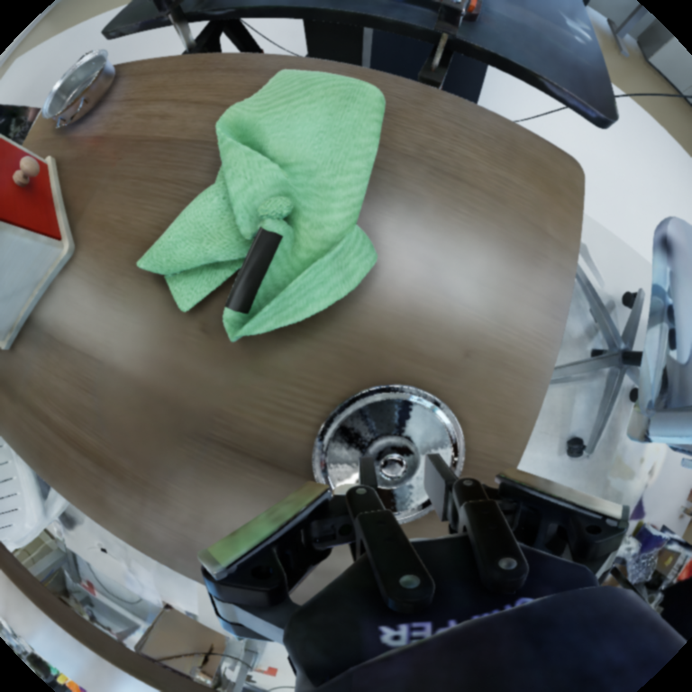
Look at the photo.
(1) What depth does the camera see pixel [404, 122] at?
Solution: 0.181 meters
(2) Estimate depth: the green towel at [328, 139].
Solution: 0.136 meters
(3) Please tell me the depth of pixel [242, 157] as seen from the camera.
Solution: 0.143 meters
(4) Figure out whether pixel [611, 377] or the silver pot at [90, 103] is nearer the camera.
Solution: the silver pot at [90, 103]
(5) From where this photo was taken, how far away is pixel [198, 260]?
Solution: 0.167 meters
